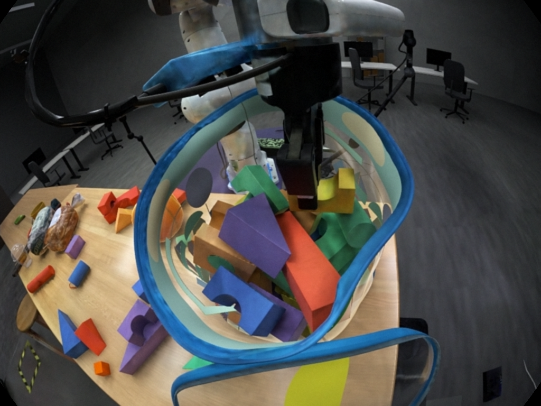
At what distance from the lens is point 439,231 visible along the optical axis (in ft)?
4.868

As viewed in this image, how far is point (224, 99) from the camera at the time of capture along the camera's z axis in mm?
524

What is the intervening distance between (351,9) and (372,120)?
0.153m

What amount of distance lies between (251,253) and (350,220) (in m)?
0.119

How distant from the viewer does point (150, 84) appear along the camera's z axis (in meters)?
0.126

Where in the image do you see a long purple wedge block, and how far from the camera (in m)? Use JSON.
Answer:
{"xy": [136, 359], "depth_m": 0.283}

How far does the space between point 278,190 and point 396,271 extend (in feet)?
0.913

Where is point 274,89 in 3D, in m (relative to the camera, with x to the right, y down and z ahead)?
(0.003, -0.086, 0.155)

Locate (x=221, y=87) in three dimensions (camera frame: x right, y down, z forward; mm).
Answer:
(-27, -63, 109)

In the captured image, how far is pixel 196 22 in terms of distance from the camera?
16.63 inches

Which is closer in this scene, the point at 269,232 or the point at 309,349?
the point at 309,349

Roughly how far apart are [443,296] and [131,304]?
66.81 inches

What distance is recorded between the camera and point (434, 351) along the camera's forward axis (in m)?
0.142

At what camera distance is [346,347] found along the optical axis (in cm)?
10.2

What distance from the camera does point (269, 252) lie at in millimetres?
205

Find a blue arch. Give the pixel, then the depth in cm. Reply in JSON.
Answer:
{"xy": [251, 303], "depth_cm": 19.0}

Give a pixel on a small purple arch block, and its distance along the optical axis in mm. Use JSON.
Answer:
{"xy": [139, 322], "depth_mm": 311}

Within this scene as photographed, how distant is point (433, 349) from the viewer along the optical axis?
14.2cm

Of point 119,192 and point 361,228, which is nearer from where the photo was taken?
point 361,228

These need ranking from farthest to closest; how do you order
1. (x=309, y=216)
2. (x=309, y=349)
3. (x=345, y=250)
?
(x=309, y=216)
(x=345, y=250)
(x=309, y=349)
